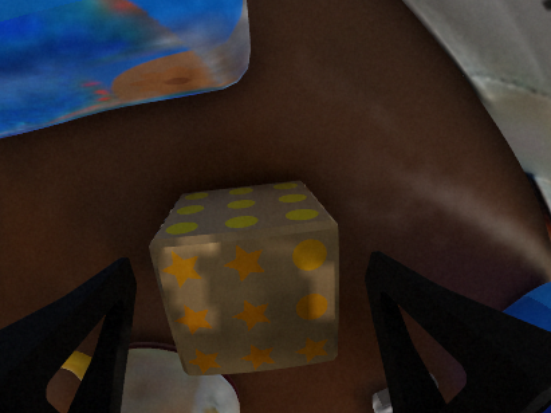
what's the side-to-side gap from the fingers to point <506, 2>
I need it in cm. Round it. 9 cm to the right
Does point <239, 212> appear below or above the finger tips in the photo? above
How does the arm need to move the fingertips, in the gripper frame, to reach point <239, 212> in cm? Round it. 0 cm to the left, 2 cm up and 1 cm forward
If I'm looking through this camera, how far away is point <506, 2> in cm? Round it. 8 cm
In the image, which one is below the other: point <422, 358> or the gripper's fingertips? point <422, 358>
